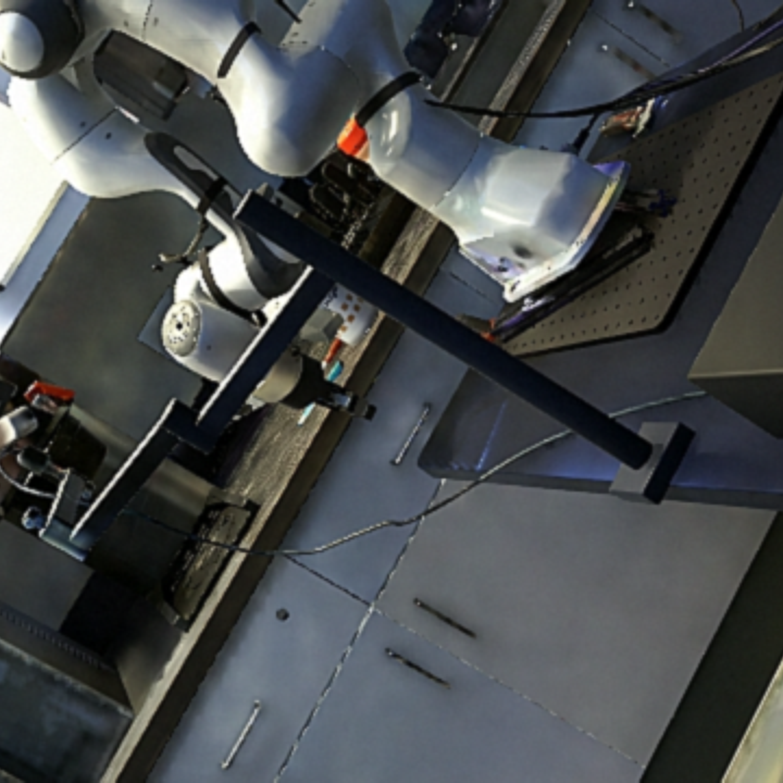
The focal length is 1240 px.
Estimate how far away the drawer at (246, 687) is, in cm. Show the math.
Real size ≈ 16.4 cm
Opposite edges: (211, 667), (306, 721)
Size in the image = sqrt((306 - 211)^2 + (721 - 667)^2) = 109 px
Distance from the camera = focal length * real size / size in the image = 1240 * 16.4 / 109 = 186.6 cm
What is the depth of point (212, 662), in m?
1.77
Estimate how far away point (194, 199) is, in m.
1.52
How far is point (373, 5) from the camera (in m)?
1.41
